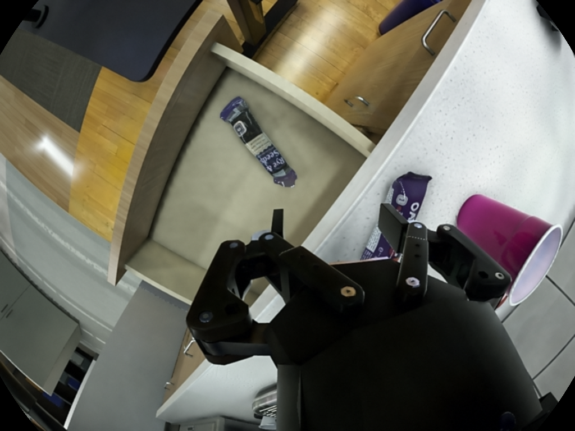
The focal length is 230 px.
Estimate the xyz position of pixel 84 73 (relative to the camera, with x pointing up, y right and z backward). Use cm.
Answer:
(80.3, -114.6, -72.5)

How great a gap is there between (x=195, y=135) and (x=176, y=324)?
1.263 metres

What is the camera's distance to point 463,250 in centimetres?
9.2

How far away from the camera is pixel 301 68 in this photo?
85.4 centimetres

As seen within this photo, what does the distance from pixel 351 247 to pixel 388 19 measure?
1012 mm

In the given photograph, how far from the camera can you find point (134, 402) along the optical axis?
62.4 centimetres

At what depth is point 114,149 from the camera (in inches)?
37.22

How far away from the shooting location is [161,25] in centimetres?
17.5

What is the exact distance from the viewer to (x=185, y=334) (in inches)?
44.44

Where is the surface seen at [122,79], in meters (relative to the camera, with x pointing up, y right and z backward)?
(0.690, -0.839, -0.793)

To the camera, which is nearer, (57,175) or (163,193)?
(163,193)

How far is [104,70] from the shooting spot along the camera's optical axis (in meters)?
0.749

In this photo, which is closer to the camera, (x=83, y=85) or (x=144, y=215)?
(x=144, y=215)

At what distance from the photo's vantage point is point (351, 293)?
7.2 cm

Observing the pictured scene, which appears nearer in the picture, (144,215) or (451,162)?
(451,162)

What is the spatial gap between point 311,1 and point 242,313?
1.195 meters

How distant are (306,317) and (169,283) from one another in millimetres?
360
